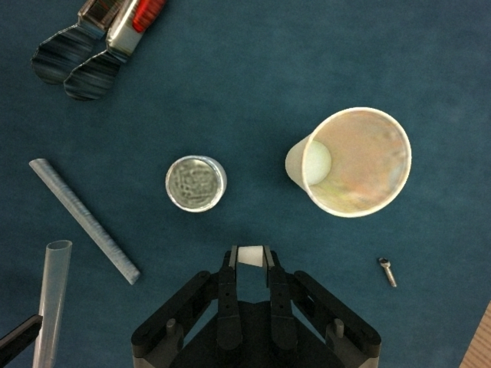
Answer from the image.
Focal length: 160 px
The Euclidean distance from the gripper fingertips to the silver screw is 177 millimetres.
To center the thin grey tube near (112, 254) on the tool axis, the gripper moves 170 millimetres left and 12 millimetres down.
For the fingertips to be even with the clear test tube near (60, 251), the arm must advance 20 millimetres.
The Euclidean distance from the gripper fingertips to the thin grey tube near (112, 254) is 172 millimetres.
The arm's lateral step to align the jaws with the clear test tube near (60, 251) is 229 millimetres left.
